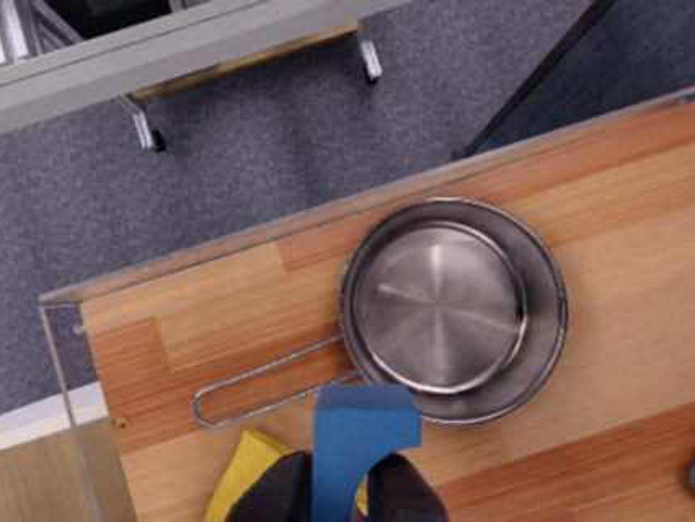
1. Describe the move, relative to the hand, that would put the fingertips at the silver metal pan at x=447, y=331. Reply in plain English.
Should be 5.2 cm to the right, 4.0 cm up and 6.8 cm forward.
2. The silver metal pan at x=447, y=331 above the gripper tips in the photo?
Yes.
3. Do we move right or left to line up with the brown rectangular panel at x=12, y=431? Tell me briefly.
Should be left.
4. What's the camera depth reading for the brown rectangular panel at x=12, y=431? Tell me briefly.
Its depth is about 31.9 cm.
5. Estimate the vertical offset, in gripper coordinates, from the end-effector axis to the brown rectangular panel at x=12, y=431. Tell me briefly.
You'd move 5.2 cm down.
